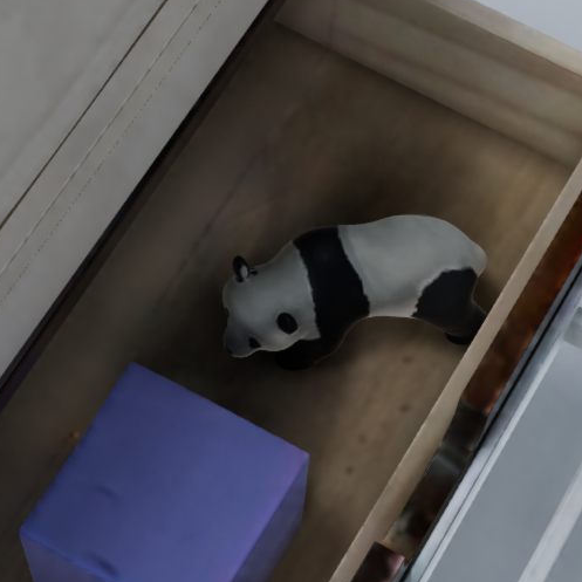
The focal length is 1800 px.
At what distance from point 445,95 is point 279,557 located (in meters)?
0.179

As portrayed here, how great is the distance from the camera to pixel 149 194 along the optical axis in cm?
52.2

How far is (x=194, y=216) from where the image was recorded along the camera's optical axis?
60.7 cm

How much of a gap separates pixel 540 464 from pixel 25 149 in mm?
325

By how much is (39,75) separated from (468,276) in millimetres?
182

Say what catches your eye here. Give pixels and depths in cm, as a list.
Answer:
- purple block (184, 569): 48.6 cm

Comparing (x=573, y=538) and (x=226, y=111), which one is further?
(x=573, y=538)

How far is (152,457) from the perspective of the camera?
501 millimetres

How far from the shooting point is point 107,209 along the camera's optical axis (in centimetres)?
50.1

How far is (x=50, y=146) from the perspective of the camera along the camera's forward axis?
0.448 meters

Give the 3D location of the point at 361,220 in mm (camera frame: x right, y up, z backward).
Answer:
(24, 24, -609)

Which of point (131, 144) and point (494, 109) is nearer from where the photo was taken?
point (131, 144)

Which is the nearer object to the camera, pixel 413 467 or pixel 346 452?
pixel 413 467

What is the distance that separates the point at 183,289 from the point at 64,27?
17.4cm

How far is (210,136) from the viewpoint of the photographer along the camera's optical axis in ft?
2.041

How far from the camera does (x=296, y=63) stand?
0.638m

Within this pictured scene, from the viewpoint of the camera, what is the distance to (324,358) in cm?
58.4

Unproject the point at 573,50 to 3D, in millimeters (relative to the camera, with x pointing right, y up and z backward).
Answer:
(91, 77, -583)
